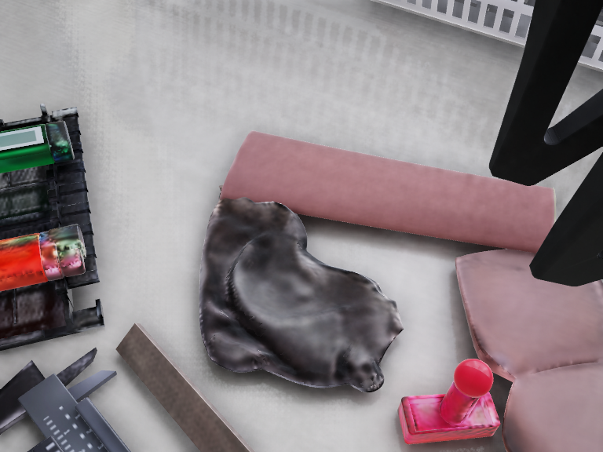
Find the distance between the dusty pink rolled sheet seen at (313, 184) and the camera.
Close to 12.8 inches.
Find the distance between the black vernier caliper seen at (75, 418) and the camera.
Close to 10.4 inches.
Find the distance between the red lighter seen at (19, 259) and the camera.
Close to 10.9 inches.
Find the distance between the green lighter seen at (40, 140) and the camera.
Close to 12.4 inches.
